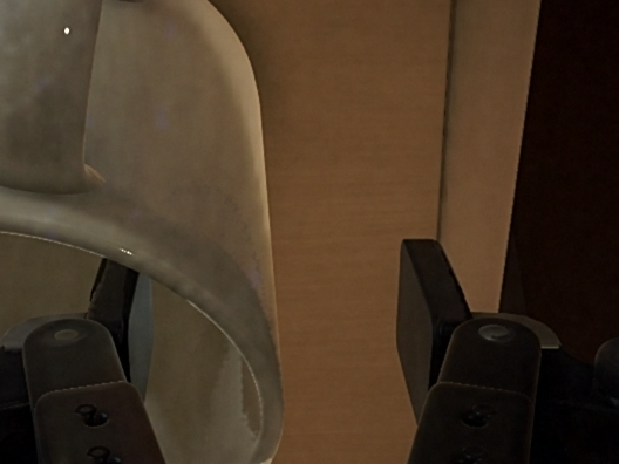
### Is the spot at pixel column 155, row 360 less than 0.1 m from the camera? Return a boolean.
False

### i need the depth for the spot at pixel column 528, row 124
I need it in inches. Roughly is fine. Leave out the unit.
25

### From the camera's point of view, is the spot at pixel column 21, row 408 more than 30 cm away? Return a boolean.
False

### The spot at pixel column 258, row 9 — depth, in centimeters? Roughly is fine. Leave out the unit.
23

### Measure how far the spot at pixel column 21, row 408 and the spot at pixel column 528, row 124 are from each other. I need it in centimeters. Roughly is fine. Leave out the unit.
54

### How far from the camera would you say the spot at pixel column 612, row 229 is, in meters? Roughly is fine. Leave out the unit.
0.43

